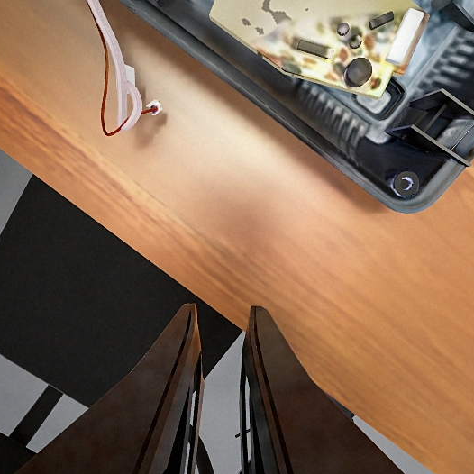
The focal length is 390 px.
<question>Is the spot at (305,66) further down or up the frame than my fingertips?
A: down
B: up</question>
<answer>B</answer>
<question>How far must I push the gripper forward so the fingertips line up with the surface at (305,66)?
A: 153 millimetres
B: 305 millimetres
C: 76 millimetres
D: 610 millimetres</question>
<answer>A</answer>
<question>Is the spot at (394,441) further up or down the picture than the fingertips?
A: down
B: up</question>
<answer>A</answer>
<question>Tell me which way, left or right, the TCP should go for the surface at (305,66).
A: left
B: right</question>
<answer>B</answer>
